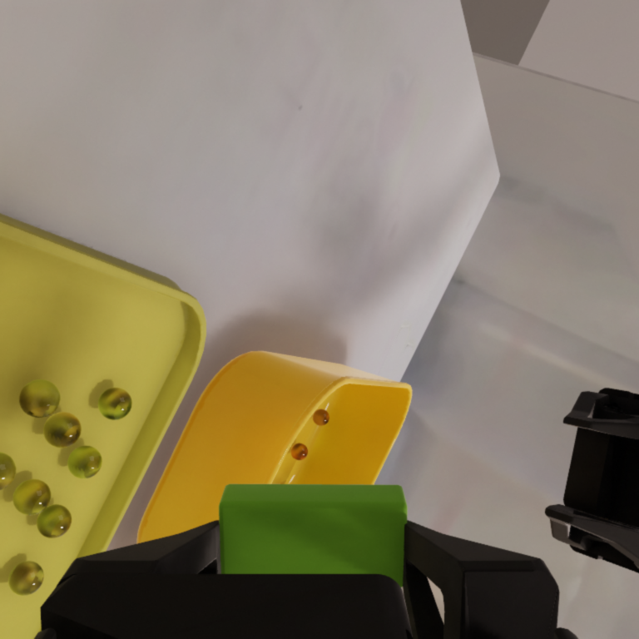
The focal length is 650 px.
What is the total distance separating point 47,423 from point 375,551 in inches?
4.91

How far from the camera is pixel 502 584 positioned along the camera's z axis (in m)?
0.133

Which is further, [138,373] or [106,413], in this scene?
[138,373]

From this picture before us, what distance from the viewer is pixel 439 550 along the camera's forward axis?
0.152 meters

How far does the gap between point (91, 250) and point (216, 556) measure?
109 millimetres

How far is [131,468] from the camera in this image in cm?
29.6

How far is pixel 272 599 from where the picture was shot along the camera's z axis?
12.6 centimetres

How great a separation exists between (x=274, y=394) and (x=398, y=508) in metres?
0.130

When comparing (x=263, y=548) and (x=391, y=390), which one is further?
(x=391, y=390)

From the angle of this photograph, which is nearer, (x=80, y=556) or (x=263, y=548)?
(x=263, y=548)

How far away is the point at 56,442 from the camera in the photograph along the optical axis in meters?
0.232

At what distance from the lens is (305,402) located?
31.1cm

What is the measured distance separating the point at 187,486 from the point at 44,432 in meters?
0.103

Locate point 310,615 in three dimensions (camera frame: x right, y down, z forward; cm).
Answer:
(-0.2, 5.5, 12.0)

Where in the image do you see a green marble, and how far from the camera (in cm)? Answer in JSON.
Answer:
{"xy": [111, 398], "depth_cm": 25.3}

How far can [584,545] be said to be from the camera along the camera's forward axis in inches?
14.44

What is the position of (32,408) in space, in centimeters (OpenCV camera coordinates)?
(-9.6, 3.0, 21.5)

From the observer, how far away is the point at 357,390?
513 millimetres
